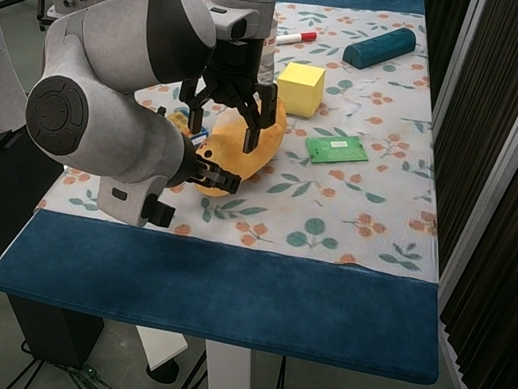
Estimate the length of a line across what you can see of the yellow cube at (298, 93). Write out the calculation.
Real span ≈ 9.7 cm
Edges: (294, 114), (304, 64)
Span in the image = √((304 - 294)² + (114 - 64)²) = 51 px
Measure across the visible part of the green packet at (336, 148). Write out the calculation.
Real span ≈ 9.5 cm
Edges: (308, 150), (363, 148)
Span in the image = √((363 - 308)² + (150 - 148)²) = 55 px
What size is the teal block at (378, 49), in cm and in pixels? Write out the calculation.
Real span ≈ 17.4 cm
Edges: (344, 61), (415, 37)
Span in the image = √((415 - 344)² + (61 - 37)²) = 75 px
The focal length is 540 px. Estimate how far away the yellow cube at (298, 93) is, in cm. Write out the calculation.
Depth = focal length × real span / span in the image = 540 × 9.7 / 51 = 102.7 cm
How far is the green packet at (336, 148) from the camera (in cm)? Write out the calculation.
Depth = focal length × real span / span in the image = 540 × 9.5 / 55 = 93.3 cm
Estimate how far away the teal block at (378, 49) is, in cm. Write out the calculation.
Depth = focal length × real span / span in the image = 540 × 17.4 / 75 = 125.3 cm
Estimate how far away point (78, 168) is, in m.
0.520
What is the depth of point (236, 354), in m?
0.909
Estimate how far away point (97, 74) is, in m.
0.533
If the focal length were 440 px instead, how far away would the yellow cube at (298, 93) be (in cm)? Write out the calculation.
Depth = focal length × real span / span in the image = 440 × 9.7 / 51 = 83.7 cm
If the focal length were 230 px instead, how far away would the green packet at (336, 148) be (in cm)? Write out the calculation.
Depth = focal length × real span / span in the image = 230 × 9.5 / 55 = 39.7 cm
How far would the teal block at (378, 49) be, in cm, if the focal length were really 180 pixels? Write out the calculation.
Depth = focal length × real span / span in the image = 180 × 17.4 / 75 = 41.8 cm
